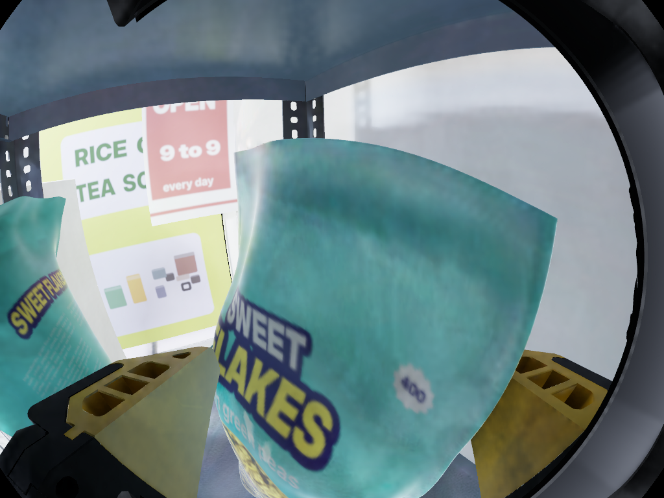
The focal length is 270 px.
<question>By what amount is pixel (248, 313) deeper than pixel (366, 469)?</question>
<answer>4.7 cm</answer>
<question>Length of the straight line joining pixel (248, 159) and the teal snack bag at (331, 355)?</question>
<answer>12.4 cm</answer>
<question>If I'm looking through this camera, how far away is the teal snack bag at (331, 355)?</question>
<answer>8.9 cm</answer>
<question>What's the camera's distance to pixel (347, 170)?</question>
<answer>7.5 cm</answer>
